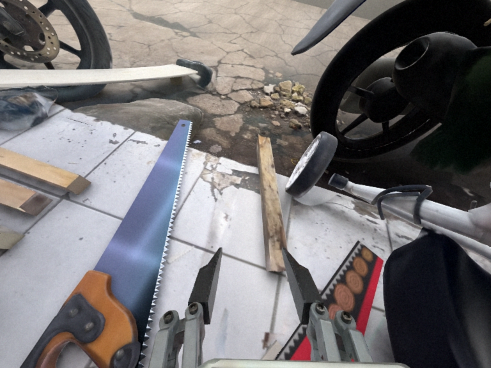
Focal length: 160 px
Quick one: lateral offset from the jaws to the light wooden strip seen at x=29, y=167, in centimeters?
Roughly 38 cm left for the light wooden strip seen at x=29, y=167.
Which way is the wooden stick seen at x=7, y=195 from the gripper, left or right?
It's left for the wooden stick seen at x=7, y=195.
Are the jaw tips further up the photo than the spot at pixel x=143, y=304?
Yes.
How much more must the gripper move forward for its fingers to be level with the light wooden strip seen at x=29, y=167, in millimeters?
135 mm.
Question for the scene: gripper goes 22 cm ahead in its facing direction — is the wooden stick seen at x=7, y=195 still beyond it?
no
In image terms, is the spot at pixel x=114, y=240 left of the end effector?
yes
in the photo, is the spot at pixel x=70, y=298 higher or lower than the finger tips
The spot at pixel x=70, y=298 is lower in the photo.
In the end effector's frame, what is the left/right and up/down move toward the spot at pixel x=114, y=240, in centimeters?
Aligning the claw with the spot at pixel x=114, y=240 in the tool frame takes 21 cm left and 5 cm down.
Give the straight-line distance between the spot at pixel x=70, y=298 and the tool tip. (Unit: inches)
The fingertips are 9 in from the spot at pixel x=70, y=298.
